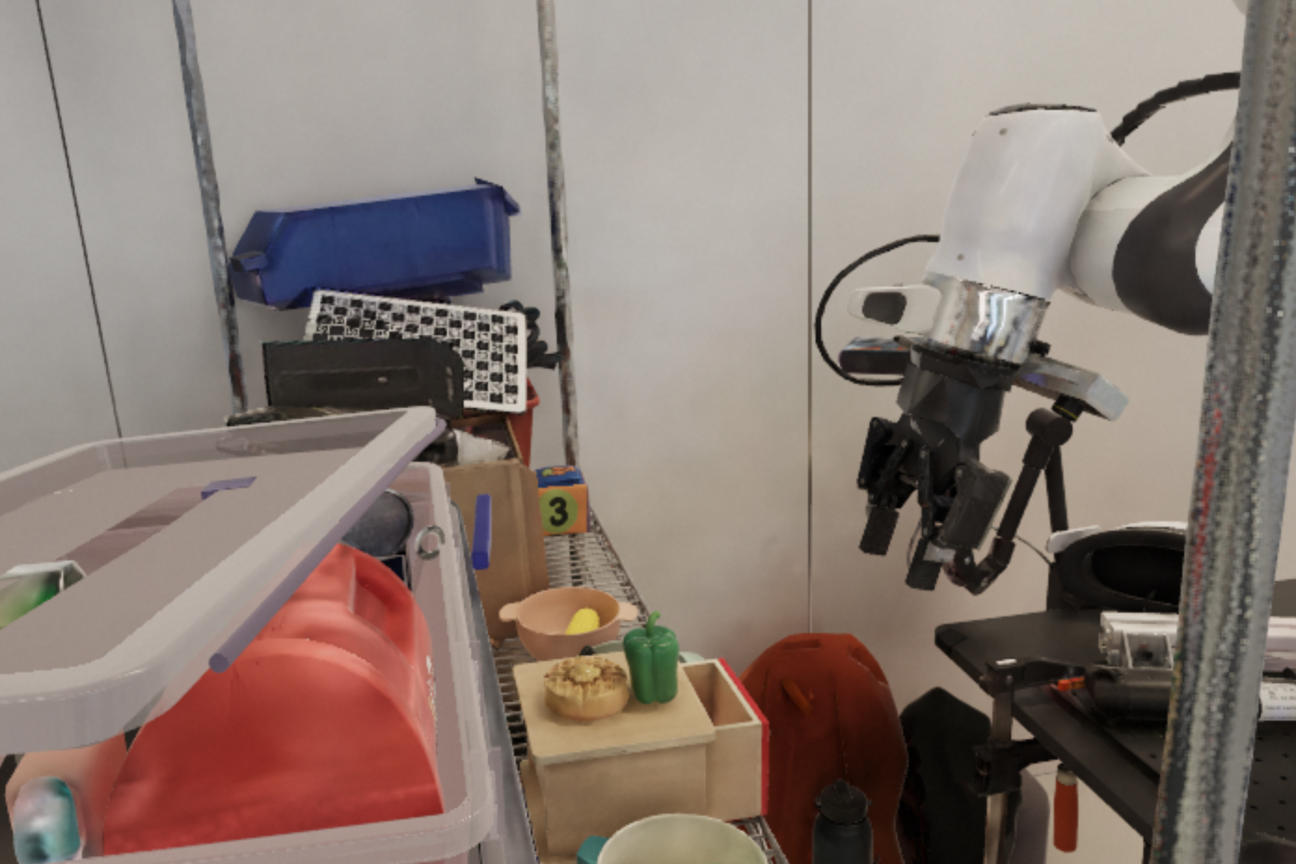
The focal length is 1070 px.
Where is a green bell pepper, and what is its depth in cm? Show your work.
Position in the image: (661, 650)
Edges: (646, 624), (663, 703)
Size in pixels = √((663 - 646)² + (703 - 624)²) = 81 px
True size ≈ 6.7 cm
Depth = focal length · true size / size in pixels = 1070 · 6.7 / 81 = 88.5 cm
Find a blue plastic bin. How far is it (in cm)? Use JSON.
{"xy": [440, 248], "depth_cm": 153.4}
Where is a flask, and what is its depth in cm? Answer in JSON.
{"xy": [831, 853], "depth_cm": 163.6}
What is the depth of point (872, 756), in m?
1.741
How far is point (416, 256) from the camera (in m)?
1.532
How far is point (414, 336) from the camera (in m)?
1.472
